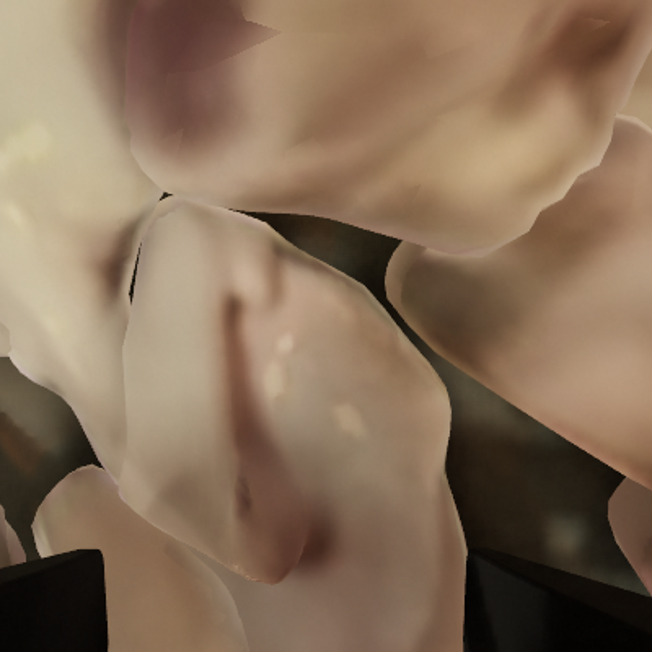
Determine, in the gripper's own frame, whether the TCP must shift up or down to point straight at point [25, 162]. Up
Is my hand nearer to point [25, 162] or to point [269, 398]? Point [269, 398]
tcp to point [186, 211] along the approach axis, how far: Approximately 0.7 inches
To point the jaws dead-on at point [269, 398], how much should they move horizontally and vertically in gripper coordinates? Left 0.1 inches, up 0.9 inches
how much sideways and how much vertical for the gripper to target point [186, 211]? Left 0.5 inches, up 1.8 inches
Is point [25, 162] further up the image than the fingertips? Yes
